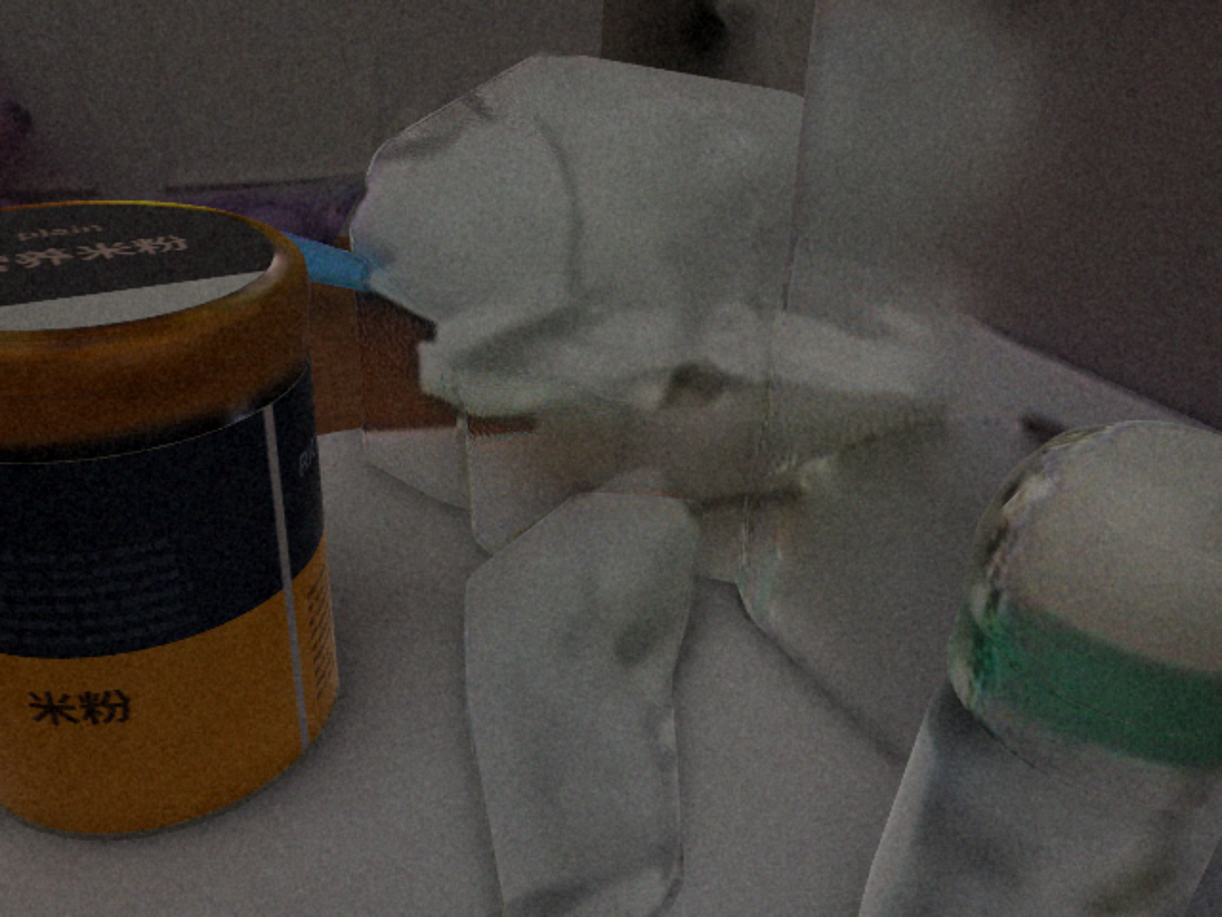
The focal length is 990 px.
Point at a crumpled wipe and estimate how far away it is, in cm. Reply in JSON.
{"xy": [562, 761], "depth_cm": 34.2}
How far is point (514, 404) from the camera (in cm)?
42.6
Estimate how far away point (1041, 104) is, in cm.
26.6
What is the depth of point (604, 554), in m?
0.414
